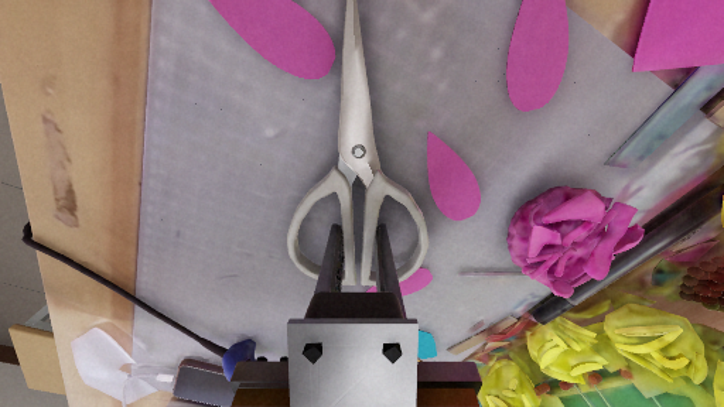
**How much is the distance from the pink petal seen at (x=280, y=47) to the translucent blue-grey strip seen at (x=655, y=125)?**
192mm

**How far away does the white paper scrap seen at (x=91, y=352) sit from the point where this was shot?**
249mm

**depth check: the spot at (x=156, y=304) vs the pink petal seen at (x=280, y=47), which is farther**
the spot at (x=156, y=304)

**Tell me the distance from the viewpoint to the white scissors seen at (x=362, y=144).**
134mm

**Who's farther from the camera here, the spot at (x=187, y=303) or the pink flower seen at (x=543, y=233)?**
the spot at (x=187, y=303)

**Give the depth of the translucent blue-grey strip seen at (x=655, y=125) relative to the camera.**
138mm

**Which object has the greater depth, the spot at (x=608, y=201) or the spot at (x=369, y=17)?**
the spot at (x=608, y=201)

**Distance from camera: which is greater, the spot at (x=573, y=164) or the spot at (x=232, y=72)?**
the spot at (x=573, y=164)

